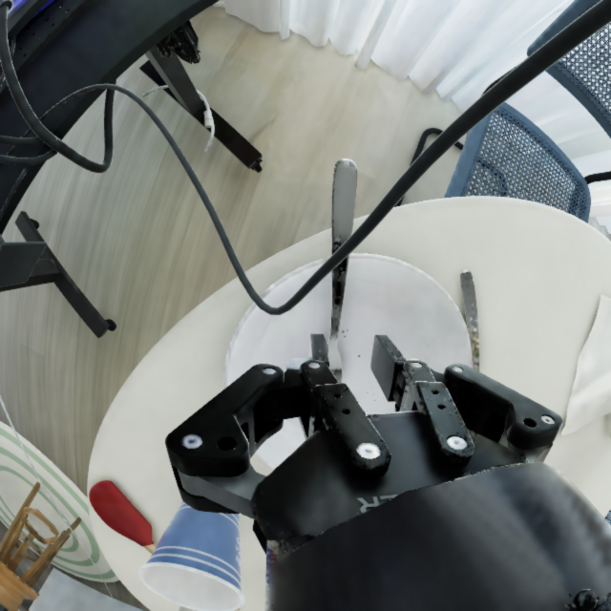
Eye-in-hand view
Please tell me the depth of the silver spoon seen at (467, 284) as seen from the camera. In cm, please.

24.3 cm

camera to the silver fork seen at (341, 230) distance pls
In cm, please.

17.3 cm

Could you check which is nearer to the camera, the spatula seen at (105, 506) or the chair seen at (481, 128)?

the spatula

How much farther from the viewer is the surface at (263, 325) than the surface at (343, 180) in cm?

5.4 cm

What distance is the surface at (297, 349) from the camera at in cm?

23.7 cm

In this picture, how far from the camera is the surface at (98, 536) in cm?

28.2 cm

